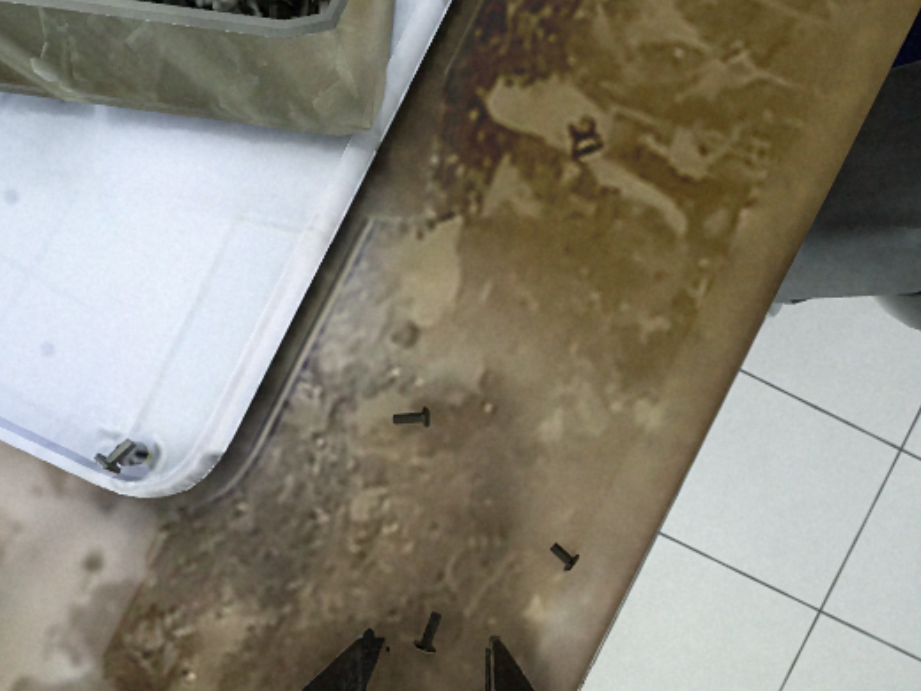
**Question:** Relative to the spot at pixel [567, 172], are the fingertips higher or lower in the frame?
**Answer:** lower

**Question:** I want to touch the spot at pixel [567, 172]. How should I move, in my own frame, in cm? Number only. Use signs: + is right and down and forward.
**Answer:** 2.4, -7.4, 4.2

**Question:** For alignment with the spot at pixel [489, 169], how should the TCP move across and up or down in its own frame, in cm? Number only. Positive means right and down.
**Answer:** 1.0, -7.4

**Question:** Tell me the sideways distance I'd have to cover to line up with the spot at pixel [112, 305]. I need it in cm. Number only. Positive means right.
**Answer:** -5.4

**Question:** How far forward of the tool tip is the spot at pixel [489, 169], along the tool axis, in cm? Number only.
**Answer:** 4.2

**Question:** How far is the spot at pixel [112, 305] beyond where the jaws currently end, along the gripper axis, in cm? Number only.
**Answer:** 2.3

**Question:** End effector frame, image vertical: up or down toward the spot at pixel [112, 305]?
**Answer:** up

